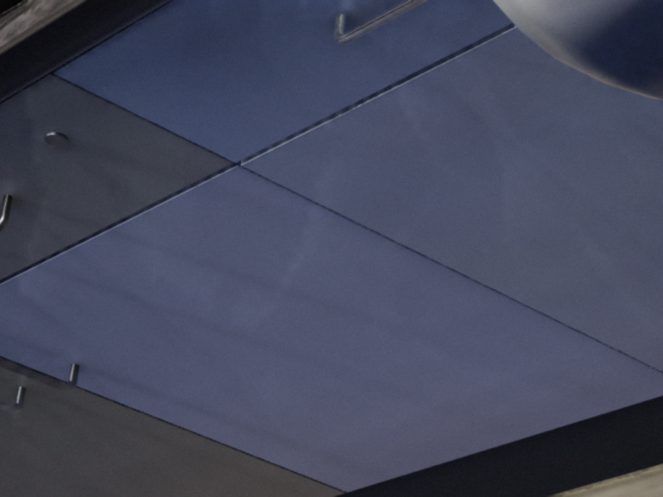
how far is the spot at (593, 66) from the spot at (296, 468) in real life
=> 1.73 metres
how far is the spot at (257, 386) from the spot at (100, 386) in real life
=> 0.15 metres
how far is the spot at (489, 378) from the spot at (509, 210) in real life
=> 0.32 metres
